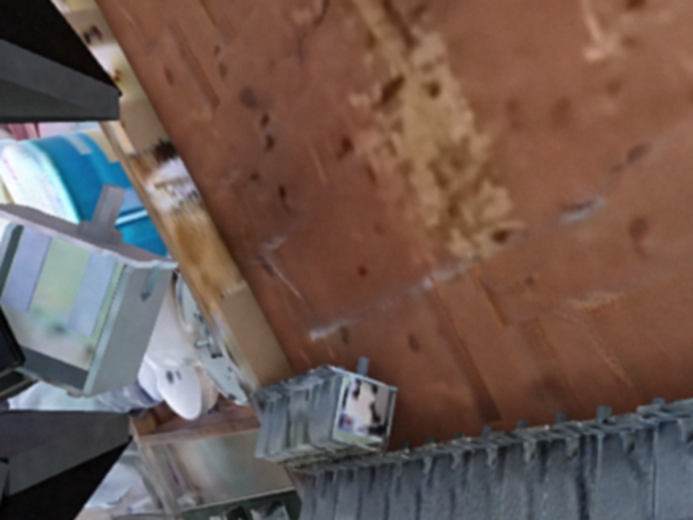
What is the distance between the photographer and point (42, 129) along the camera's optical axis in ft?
2.490

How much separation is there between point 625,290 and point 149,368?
25.53 inches

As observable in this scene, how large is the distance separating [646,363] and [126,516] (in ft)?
3.260

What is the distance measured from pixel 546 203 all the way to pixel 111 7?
0.297m

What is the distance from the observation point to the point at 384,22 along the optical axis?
29.2 cm

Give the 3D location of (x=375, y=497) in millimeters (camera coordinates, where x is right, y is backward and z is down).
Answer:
(15, -362, 116)

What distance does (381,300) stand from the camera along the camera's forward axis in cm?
35.9

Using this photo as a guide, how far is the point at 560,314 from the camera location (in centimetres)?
27.5

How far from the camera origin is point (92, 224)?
0.187m

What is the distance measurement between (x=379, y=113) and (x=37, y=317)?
171 millimetres

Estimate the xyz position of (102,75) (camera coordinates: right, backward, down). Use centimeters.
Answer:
(-4.6, -15.5, -3.5)

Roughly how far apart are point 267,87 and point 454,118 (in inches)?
4.57

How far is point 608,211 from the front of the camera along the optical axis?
243mm

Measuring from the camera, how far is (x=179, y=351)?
67.1 centimetres

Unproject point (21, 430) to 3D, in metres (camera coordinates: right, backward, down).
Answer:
(-0.058, -0.145, 0.031)

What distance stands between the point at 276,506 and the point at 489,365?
1.810ft

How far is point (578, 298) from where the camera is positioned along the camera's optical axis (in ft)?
0.873

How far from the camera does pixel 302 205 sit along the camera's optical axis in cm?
38.0
